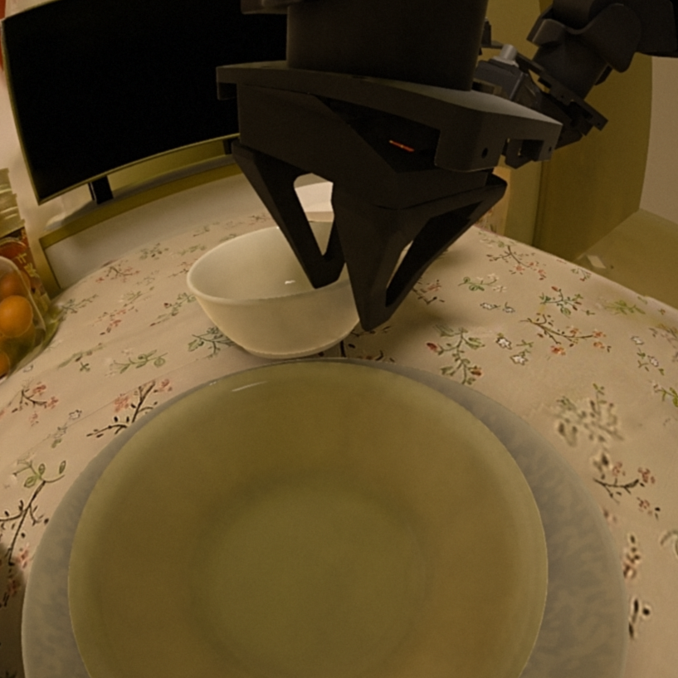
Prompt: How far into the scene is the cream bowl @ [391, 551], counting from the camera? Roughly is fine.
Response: Around 9 cm

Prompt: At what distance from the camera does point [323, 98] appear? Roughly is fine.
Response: Around 42 cm

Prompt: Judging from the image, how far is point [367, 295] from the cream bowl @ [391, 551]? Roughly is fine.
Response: Around 8 cm

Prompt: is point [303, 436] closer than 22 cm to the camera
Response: Yes

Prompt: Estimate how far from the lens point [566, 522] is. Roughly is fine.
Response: Around 8 cm

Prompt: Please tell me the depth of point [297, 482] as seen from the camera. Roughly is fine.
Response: Around 11 cm

